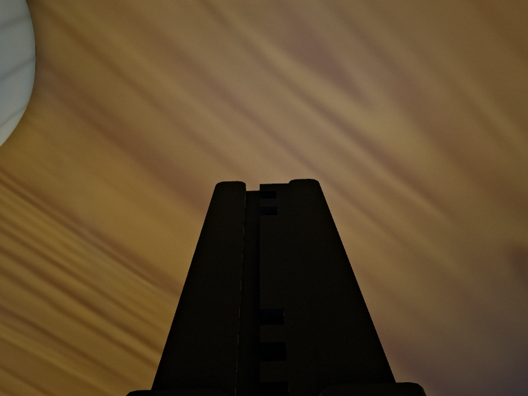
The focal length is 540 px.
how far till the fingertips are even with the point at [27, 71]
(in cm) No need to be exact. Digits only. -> 12
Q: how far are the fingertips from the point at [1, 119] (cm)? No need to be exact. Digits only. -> 14
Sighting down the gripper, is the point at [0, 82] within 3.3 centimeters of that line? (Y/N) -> N.
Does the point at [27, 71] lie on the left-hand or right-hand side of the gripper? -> left
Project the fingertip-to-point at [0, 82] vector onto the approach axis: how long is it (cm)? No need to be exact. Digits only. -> 10
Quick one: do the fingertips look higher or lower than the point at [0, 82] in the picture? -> Lower.
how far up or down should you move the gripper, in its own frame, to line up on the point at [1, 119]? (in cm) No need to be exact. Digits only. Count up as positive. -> -2
